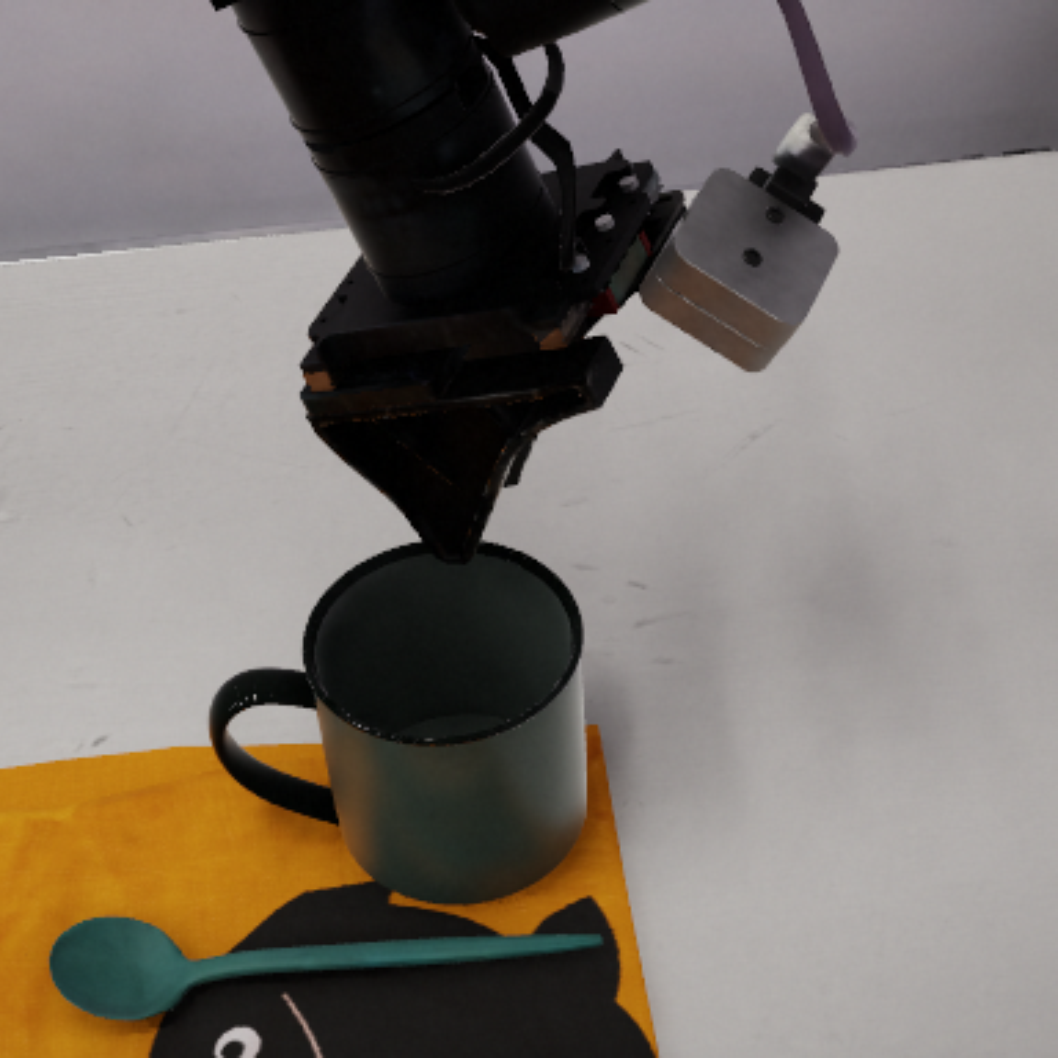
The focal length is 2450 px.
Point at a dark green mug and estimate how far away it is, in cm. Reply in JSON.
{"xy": [425, 797], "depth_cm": 77.4}
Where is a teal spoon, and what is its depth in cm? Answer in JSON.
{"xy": [119, 965], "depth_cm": 80.6}
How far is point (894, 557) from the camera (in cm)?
91.4
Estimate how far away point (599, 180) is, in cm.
72.4
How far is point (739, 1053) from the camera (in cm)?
76.6
